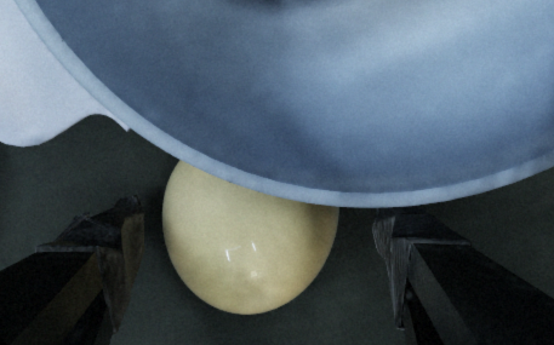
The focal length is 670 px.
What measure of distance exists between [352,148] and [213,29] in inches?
1.52

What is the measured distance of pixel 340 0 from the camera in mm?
147

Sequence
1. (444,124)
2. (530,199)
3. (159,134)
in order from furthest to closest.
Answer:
(530,199) → (444,124) → (159,134)

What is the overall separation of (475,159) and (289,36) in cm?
5.1

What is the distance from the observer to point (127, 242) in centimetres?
15.0

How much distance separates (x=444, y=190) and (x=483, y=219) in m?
0.066

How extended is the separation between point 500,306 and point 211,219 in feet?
0.197

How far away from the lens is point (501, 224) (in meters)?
0.171

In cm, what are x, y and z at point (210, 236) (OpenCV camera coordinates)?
(-1.4, 1.3, 13.9)

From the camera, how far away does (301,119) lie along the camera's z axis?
134 mm

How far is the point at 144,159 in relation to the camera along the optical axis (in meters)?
0.165

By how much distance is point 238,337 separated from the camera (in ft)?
0.601

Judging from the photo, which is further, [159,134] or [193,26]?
[193,26]

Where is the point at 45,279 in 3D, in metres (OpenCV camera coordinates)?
(-0.041, 0.019, 0.121)

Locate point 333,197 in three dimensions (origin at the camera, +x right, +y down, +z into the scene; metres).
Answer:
(0.009, 0.004, 0.110)

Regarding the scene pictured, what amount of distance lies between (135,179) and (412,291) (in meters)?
0.072

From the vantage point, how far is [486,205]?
0.169 metres

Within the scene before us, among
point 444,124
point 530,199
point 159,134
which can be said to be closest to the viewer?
point 159,134

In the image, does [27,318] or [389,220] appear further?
[389,220]

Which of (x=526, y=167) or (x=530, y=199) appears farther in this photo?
(x=530, y=199)

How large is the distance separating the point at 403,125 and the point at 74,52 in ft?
0.212

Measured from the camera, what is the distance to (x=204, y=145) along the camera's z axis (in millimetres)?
111

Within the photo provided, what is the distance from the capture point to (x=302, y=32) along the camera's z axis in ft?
0.481
